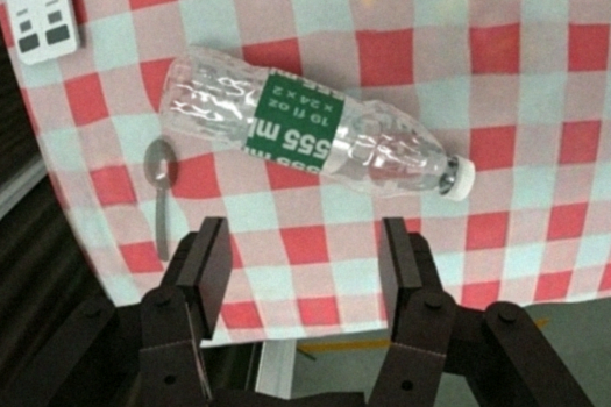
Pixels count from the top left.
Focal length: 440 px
(1) What is the distance between the camera and the transparent spoon at (154, 152)?
a) 13.1 inches
b) 39.5 inches
c) 22.7 inches
d) 68.6 inches
Solution: a) 13.1 inches
(2) Grasp planning: width of the clear plastic bottle at (268, 128)?
a) 0.5 inches
b) 4.6 inches
c) 1.0 inches
d) 2.2 inches
Solution: d) 2.2 inches
(3) How far does the camera sit from the clear plastic bottle at (268, 128)?
a) 10.2 inches
b) 19.5 inches
c) 5.4 inches
d) 2.8 inches
Solution: a) 10.2 inches
